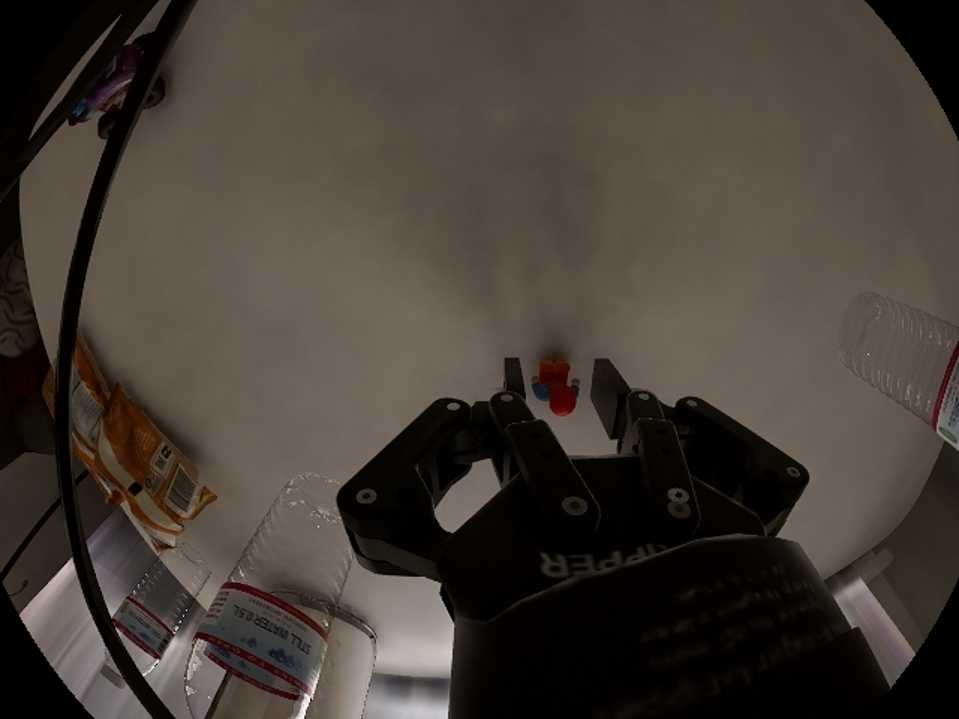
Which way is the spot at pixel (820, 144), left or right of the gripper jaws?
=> Right
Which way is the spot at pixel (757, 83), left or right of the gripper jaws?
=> Right
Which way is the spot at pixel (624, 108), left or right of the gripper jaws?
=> Right
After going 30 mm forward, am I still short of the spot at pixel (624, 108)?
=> No
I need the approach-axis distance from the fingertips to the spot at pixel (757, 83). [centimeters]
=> 2.0 cm
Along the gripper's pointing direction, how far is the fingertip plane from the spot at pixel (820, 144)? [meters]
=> 0.019 m
